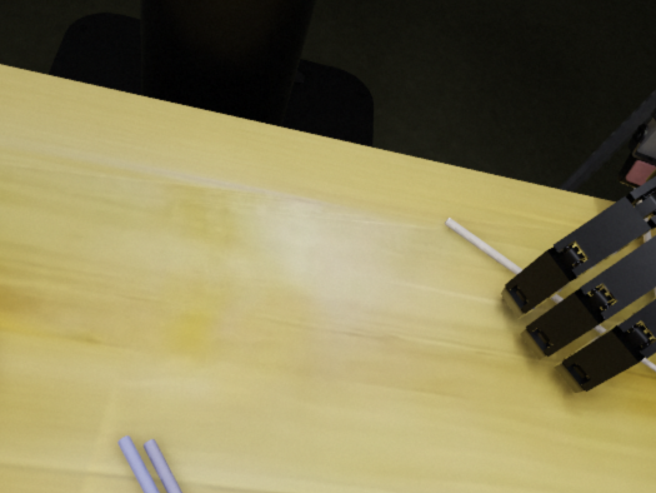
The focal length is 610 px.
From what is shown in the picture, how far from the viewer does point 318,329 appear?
1.561 ft

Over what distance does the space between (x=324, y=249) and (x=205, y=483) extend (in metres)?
0.206

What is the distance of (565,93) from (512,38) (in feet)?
0.837

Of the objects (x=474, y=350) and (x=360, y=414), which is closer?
(x=360, y=414)

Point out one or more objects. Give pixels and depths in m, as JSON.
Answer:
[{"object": "periwinkle chopstick", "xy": [139, 471], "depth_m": 0.387}, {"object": "light grey chopstick", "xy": [455, 224], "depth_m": 0.553}]

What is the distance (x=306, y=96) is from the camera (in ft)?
3.537

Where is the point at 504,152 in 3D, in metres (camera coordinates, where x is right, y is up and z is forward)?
(0.499, 0.267, 1.722)

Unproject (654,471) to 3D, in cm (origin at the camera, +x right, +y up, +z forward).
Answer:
(26.6, -18.3, 48.8)

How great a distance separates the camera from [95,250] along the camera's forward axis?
462 mm

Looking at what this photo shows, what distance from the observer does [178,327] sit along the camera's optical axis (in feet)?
1.471

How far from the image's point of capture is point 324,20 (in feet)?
5.911

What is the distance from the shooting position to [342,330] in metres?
0.481

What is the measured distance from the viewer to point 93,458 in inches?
15.40

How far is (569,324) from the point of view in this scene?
0.444 metres

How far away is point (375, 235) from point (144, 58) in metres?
0.314

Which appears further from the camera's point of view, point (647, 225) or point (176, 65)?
point (176, 65)

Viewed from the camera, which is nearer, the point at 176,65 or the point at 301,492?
the point at 301,492

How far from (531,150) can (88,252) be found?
153.1 centimetres
